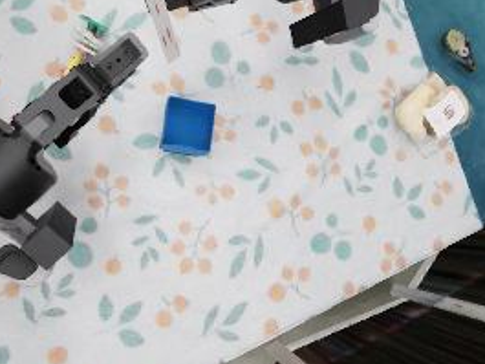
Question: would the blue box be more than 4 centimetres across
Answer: Yes.

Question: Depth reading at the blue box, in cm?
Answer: Around 48.7 centimetres.

